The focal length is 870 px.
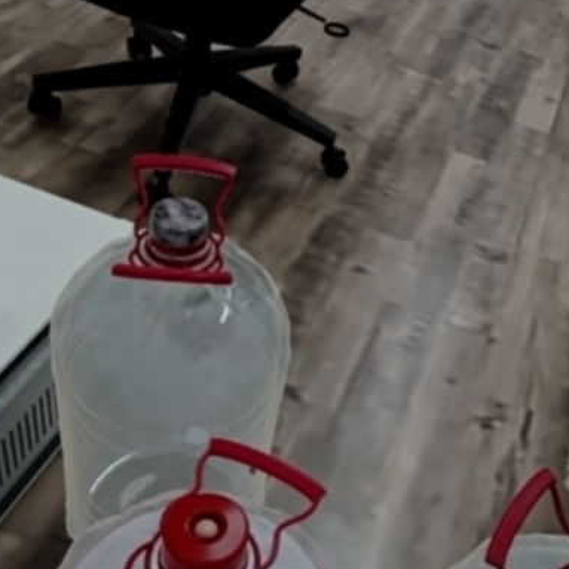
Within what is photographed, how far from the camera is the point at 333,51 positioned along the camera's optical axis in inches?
92.36

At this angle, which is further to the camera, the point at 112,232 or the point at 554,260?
the point at 554,260

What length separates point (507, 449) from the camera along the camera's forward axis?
1.38 metres

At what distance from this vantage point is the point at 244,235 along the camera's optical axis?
1717mm

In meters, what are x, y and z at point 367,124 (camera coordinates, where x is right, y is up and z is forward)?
(0.200, 0.382, 2.091)

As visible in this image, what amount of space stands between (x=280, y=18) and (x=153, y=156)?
644mm

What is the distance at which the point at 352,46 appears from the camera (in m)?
2.38

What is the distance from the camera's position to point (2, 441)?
114.2 centimetres

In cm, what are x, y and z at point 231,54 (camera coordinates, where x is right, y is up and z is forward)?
(-11.2, 49.9, 194.7)

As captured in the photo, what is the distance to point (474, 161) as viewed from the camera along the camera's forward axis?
2030 millimetres

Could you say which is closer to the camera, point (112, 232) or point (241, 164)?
point (112, 232)

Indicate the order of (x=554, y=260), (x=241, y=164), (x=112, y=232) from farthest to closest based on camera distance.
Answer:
1. (x=241, y=164)
2. (x=554, y=260)
3. (x=112, y=232)

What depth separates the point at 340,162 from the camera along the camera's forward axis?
1872mm

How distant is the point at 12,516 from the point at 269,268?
0.66 metres

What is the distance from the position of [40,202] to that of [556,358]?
0.92 meters

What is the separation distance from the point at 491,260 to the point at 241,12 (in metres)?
0.69

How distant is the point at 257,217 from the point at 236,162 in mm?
191

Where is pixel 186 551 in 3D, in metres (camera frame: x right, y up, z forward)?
(-0.067, -0.185, 0.608)

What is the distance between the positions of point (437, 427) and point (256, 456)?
2.401ft

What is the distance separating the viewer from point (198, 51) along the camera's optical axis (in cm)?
185.0

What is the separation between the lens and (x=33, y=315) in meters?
1.12

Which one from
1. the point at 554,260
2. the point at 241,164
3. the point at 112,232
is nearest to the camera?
the point at 112,232
